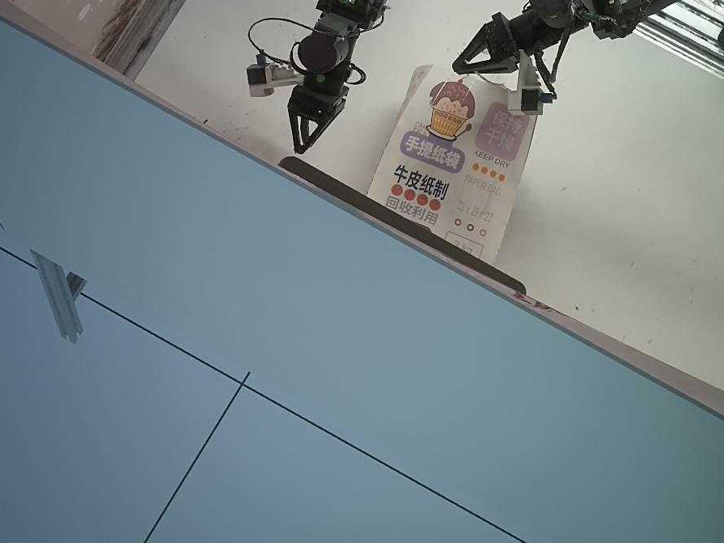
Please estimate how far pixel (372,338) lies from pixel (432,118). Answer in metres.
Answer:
0.51
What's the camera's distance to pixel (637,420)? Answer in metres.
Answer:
3.63
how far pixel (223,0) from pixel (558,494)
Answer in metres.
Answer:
1.00
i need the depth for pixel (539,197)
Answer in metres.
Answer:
4.50
